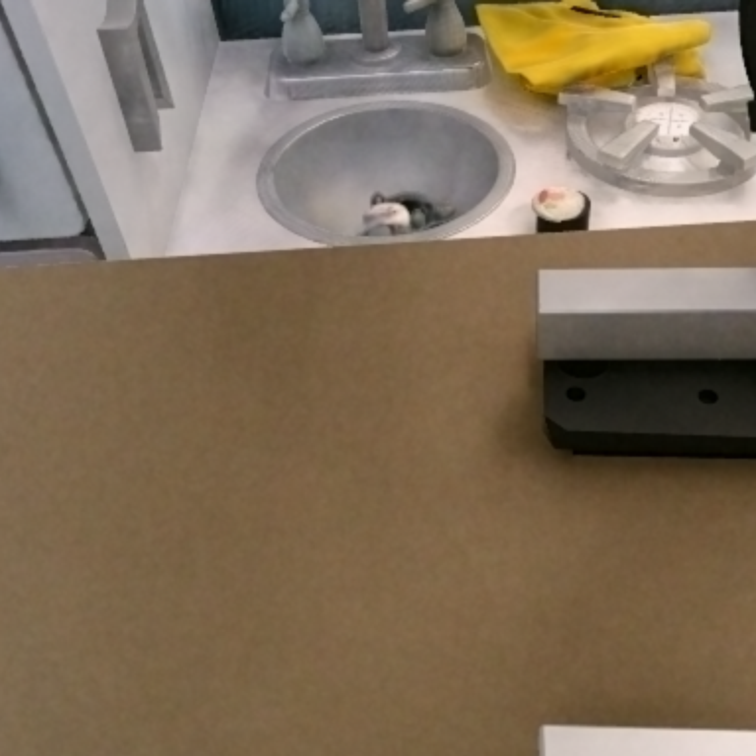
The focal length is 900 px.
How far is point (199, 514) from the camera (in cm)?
26.8
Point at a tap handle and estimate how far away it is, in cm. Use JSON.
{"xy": [445, 38], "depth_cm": 61.5}
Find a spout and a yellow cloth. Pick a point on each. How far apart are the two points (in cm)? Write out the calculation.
Spout: at (377, 8), depth ≈ 60.1 cm
Yellow cloth: at (516, 34), depth ≈ 61.9 cm
Difference in the image plane ≈ 9.5 cm
Depth difference = 61.9 - 60.1 = 1.8 cm
Distance = sqrt(difference in the image plane^2 + depth difference^2) = sqrt(9.5^2 + 1.8^2) = 9.7 cm
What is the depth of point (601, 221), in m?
0.521
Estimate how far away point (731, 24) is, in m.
0.682
